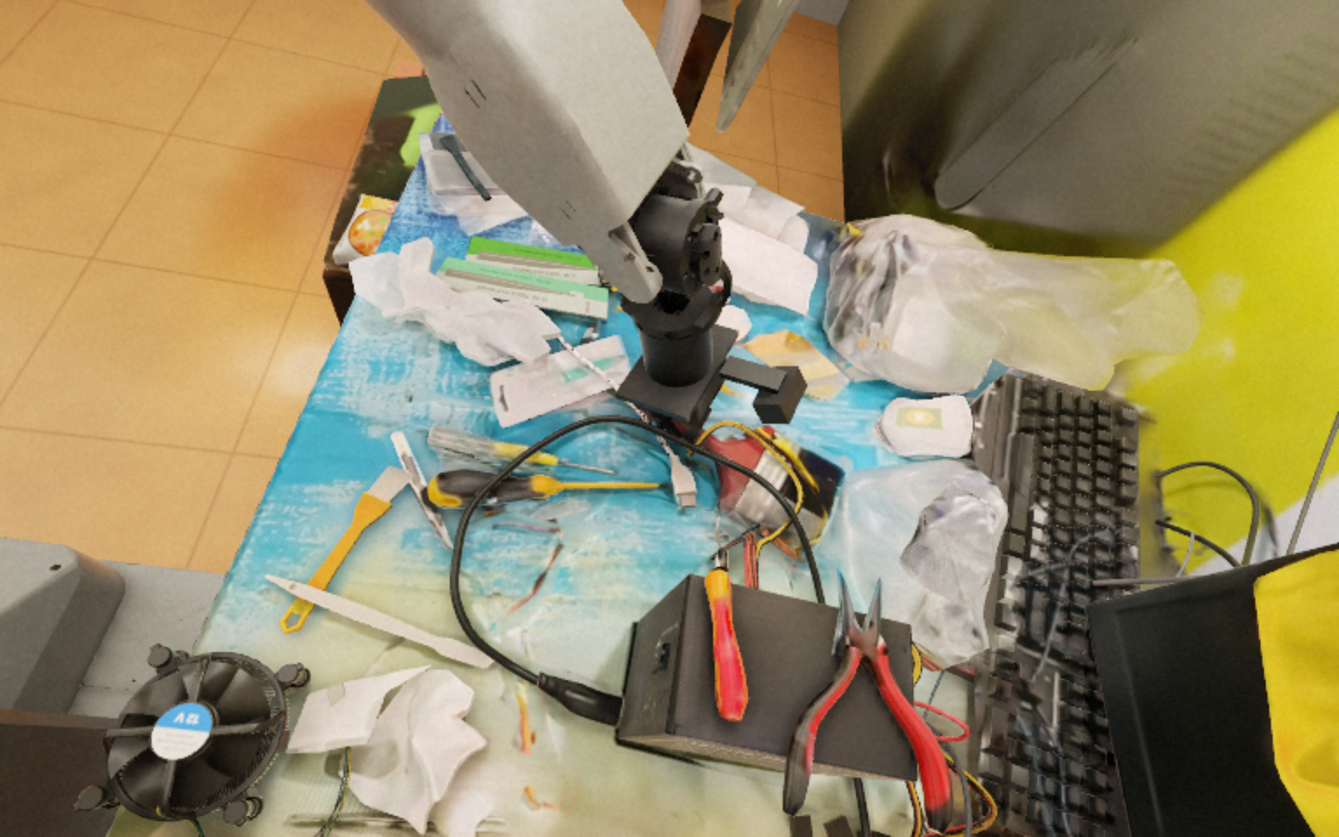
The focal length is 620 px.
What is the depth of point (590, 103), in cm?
32.0
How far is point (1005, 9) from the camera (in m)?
1.31
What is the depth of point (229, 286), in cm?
134.7
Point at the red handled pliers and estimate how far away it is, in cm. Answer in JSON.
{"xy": [862, 651], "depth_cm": 36.0}
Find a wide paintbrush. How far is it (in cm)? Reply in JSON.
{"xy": [822, 501], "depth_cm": 57.9}
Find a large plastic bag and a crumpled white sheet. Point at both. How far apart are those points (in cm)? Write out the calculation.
Large plastic bag: at (924, 330), depth ~ 65.7 cm
Crumpled white sheet: at (401, 759), depth ~ 41.2 cm
Difference across the image ~ 55.4 cm
Depth difference = 65.7 - 41.2 = 24.5 cm
Total distance = sqrt(difference across the image**2 + depth difference**2) = sqrt(55.4**2 + 24.5**2) = 60.6 cm
